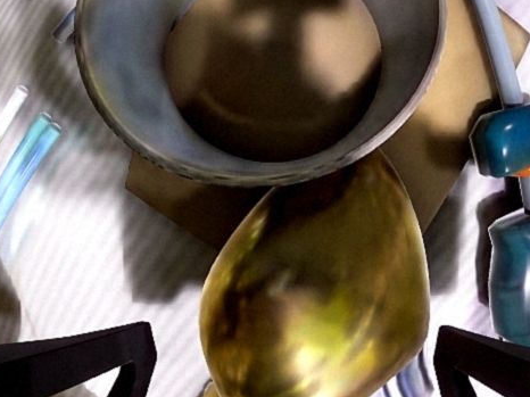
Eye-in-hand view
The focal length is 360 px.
From the wrist camera, does the glue stick at (19, 92) show up left or right of the gripper? Reply in plain English.
Answer:
To center on the glue stick at (19, 92), the arm must translate left.
Aligning with the tape core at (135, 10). Lateral correction? Vertical correction (millimetres)? Reply in plain English.
Answer:
Relative to where the gripper currently aims, the tape core lies 48 mm to the left and 103 mm up.
Work out how far left or right point (246, 74) is from the claw. Use millimetres. Reply in plain English.
Answer:
To be in line with point (246, 74), the fingertips should slide 18 mm to the left.
fingertips to the glue stick at (19, 92), forward component along the gripper's pointing direction only (millimetres)? Reply in plain English.
Answer:
The fingertips would draw level with the glue stick at (19, 92) after a forward move of 33 mm.
